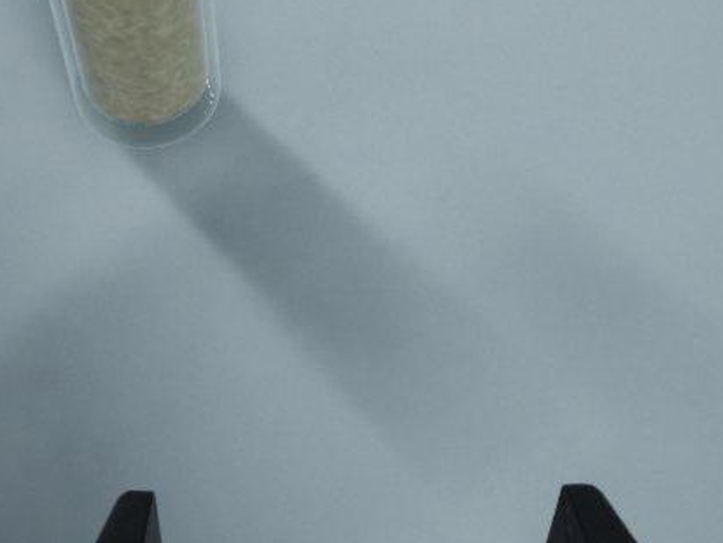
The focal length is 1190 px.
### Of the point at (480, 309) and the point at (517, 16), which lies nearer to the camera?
point at (480, 309)

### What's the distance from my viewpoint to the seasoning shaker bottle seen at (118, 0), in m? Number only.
0.252

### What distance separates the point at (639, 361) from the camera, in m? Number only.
0.282

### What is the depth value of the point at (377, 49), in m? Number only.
0.323

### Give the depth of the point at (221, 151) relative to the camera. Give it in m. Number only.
0.305

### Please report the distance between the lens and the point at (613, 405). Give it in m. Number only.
0.276

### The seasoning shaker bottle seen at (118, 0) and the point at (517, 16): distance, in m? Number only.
0.124

